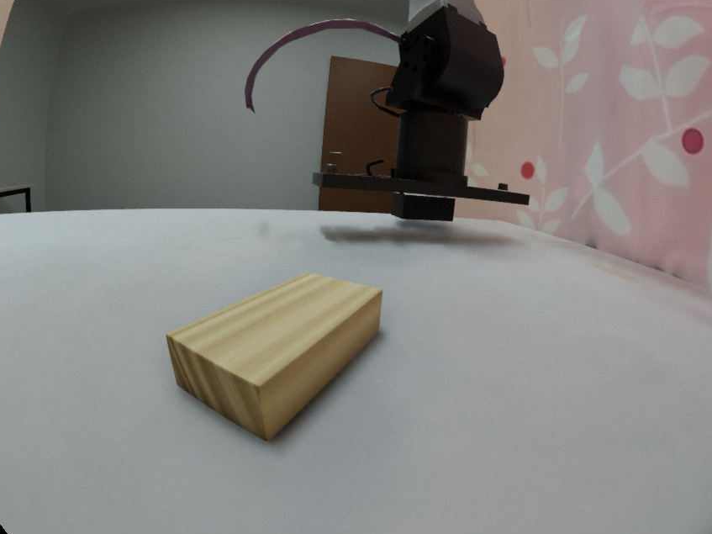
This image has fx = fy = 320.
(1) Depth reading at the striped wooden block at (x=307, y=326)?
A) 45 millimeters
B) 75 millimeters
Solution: B) 75 millimeters
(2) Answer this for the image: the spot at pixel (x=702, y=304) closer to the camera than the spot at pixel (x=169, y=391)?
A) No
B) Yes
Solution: A) No
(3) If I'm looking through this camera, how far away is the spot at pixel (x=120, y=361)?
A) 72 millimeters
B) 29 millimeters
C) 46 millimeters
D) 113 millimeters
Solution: A) 72 millimeters
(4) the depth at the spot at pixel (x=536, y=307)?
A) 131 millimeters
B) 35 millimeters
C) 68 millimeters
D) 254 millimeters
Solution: A) 131 millimeters
